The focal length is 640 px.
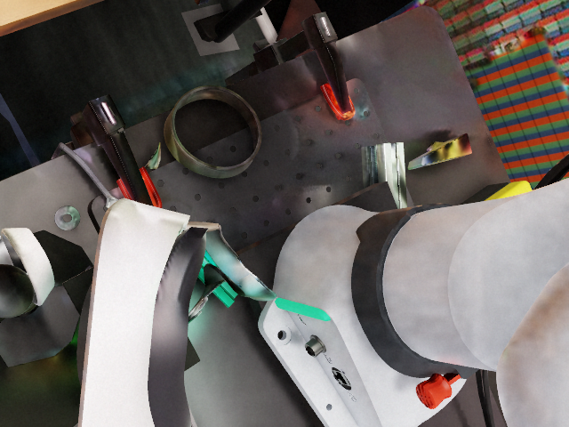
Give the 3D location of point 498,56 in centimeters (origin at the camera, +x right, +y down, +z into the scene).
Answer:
(43.0, -31.6, 128.1)

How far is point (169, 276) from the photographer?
0.366 meters

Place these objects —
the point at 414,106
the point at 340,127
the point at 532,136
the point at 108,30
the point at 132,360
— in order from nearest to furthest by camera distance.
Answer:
the point at 132,360 < the point at 340,127 < the point at 414,106 < the point at 532,136 < the point at 108,30

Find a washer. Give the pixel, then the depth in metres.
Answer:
(61, 213), 0.531 metres

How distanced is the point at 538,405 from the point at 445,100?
1.775 ft

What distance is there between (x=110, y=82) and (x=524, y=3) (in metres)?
0.863

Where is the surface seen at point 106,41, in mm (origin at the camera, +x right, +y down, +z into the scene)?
(-392, -379, 1401)

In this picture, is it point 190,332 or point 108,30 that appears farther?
point 108,30

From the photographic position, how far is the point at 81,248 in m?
0.533

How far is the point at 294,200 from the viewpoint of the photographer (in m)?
0.618

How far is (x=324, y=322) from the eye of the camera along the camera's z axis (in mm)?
492

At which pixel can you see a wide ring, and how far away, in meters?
[173,140], 0.546 meters

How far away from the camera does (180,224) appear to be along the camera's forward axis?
385mm

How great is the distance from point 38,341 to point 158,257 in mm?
219

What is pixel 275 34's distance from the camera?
1.555m

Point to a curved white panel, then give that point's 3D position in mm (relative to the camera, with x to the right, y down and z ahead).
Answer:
[124,304], at (-82, 47, 326)

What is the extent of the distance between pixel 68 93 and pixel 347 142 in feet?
2.955

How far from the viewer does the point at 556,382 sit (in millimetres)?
228

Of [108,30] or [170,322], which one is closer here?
[170,322]

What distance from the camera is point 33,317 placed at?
0.518m
